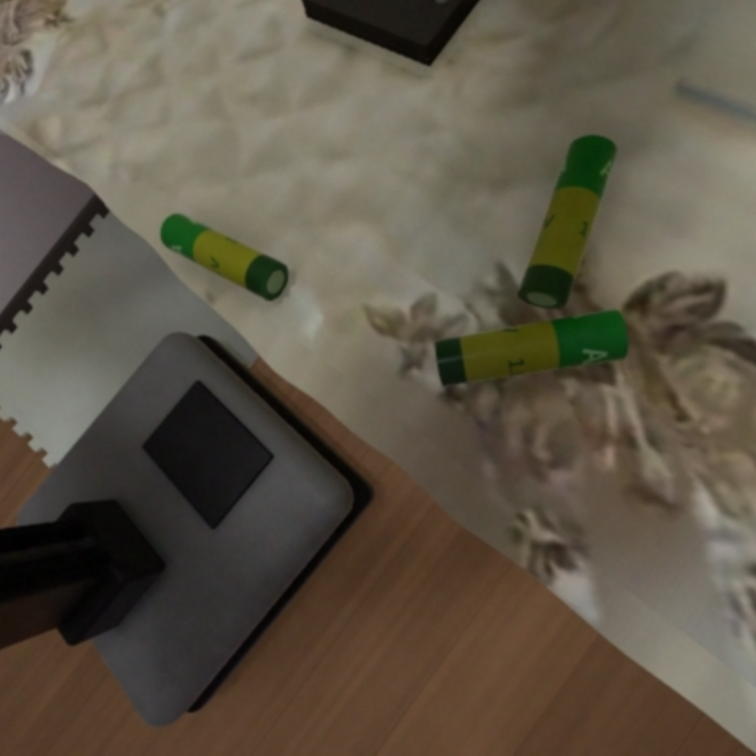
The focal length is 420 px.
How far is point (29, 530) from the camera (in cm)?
54.5
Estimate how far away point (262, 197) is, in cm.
16.2
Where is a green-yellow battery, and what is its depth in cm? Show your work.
Position in the image: (214, 250)
Opposite edges: (162, 225), (284, 286)
Span in pixels = √((284 - 162)² + (286 - 225)²) = 136 px
Physical span ≈ 5.1 cm
Depth = focal length × physical span / span in pixels = 420 × 5.1 / 136 = 15.8 cm
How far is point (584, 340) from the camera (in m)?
0.11
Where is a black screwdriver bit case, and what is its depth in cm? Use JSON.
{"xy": [430, 21], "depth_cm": 15.0}
